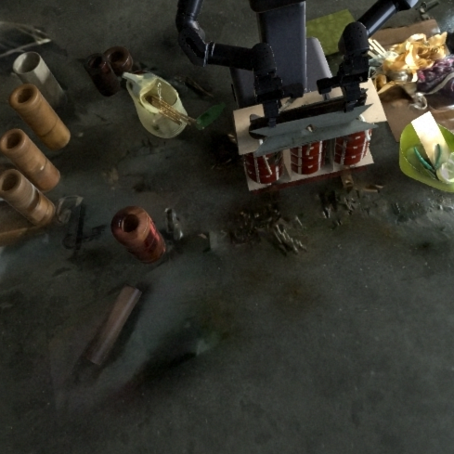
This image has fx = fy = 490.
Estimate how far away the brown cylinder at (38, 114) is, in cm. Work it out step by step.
Real size: about 41.3 cm
Opposite edges: (16, 88), (64, 146)
Size in pixels = sqrt((64 - 16)^2 + (146 - 88)^2) = 75 px
Depth = focal length * real size / size in pixels = 490 * 41.3 / 75 = 269.8 cm
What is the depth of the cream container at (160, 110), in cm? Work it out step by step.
Real size: about 39.4 cm
Opposite edges: (132, 73), (178, 133)
Size in pixels = sqrt((178 - 132)^2 + (133 - 73)^2) = 76 px
Depth = focal length * real size / size in pixels = 490 * 39.4 / 76 = 254.0 cm
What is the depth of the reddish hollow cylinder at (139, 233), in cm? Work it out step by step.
Real size: about 17.2 cm
Opposite edges: (125, 248), (152, 221)
Size in pixels = sqrt((152 - 125)^2 + (248 - 221)^2) = 38 px
Depth = focal length * real size / size in pixels = 490 * 17.2 / 38 = 221.8 cm
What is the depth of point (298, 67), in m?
2.115
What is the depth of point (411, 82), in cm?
245.8
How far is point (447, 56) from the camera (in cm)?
252.6
